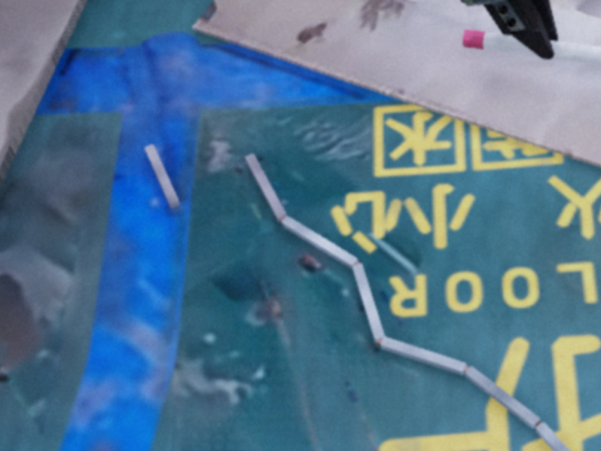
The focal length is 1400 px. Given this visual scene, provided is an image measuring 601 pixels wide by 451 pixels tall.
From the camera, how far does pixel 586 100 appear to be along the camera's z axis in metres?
0.775

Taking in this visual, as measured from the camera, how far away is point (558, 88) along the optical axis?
78.3 cm

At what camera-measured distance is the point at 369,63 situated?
0.815 metres

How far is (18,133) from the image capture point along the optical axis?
32.21 inches

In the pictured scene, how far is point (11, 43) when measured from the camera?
2.806 ft

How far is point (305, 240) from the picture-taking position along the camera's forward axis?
753mm

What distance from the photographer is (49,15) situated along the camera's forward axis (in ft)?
2.835
